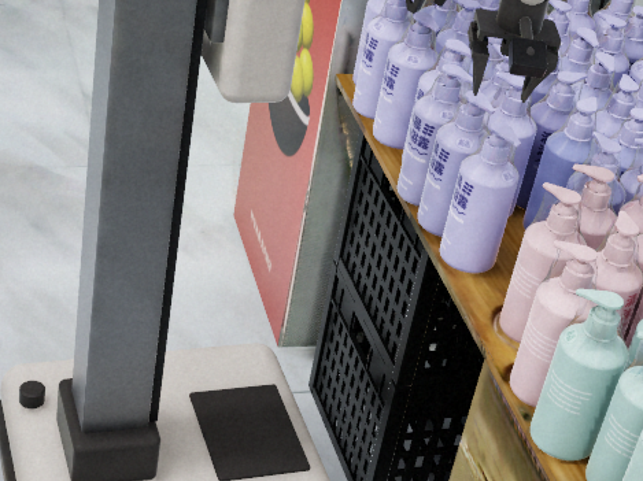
What's the z-distance of the green pump bottle @ x=577, y=372 from the camera?
A. 21.3 feet B. 10.3 feet C. 5.0 feet D. 44.2 feet
Answer:
C
Compute the depth of the surface at x=268, y=243 in camera coordinates.
A. 8.9 feet B. 13.3 feet
Answer:
A
distance camera the surface at x=498, y=198
A. 16.4 feet B. 8.3 feet C. 5.9 feet D. 11.7 feet
Answer:
C
What's the distance to the surface at x=554, y=191 from the camera position?
A. 2.0 feet B. 3.9 feet C. 5.5 feet D. 2.8 feet
Answer:
C
Depth of the surface at x=28, y=233 from the viewer?
A. 9.3 feet B. 32.1 feet C. 17.3 feet
Answer:
A
Let me know how far beyond the surface at x=623, y=214 the surface at x=26, y=466 sits along the viewing direction.
A. 4.2 feet B. 2.3 feet C. 1.3 feet D. 7.6 feet
Answer:
C
